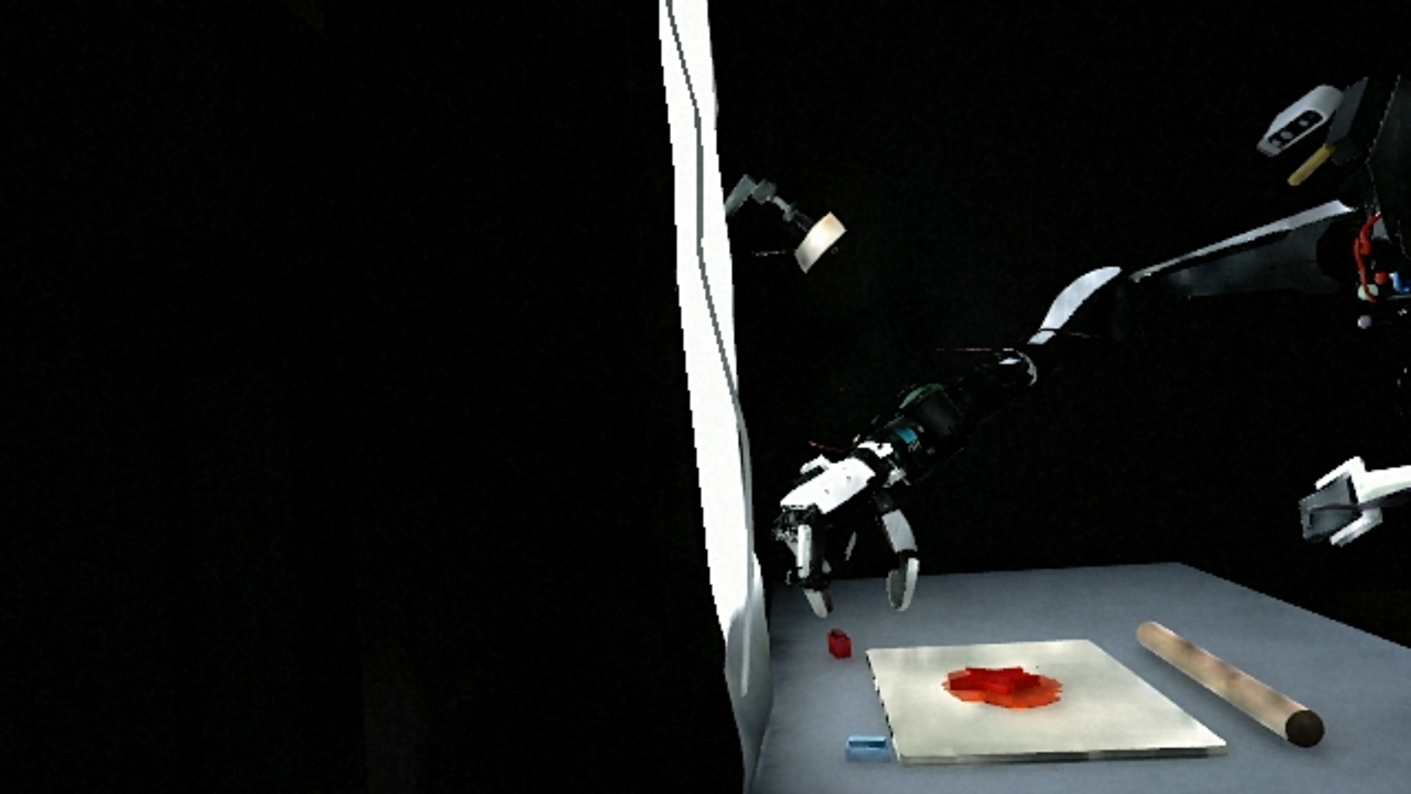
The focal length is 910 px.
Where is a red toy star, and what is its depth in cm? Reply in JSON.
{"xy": [971, 678], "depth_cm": 77.7}
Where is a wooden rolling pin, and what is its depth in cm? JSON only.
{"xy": [1295, 717], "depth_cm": 63.2}
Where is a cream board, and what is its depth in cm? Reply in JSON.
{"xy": [1090, 724], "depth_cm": 68.4}
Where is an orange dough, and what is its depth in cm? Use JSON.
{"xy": [1019, 702], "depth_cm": 73.3}
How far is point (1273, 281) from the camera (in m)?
1.054
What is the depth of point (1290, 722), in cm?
63.2
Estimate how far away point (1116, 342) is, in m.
1.129
